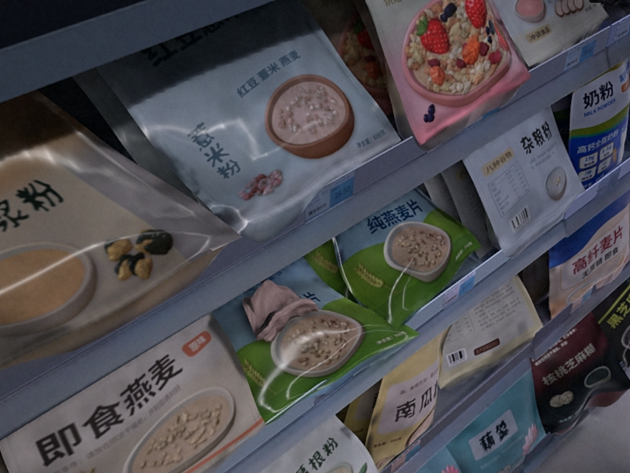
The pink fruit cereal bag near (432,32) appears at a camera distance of 969 mm.
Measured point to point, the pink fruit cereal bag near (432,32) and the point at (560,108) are 557 mm apart.
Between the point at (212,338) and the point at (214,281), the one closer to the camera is the point at (214,281).
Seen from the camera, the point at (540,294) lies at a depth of 1691 mm.
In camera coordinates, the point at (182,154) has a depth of 802 mm.
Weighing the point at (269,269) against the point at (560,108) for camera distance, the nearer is the point at (269,269).
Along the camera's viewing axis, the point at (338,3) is 1024 mm out.
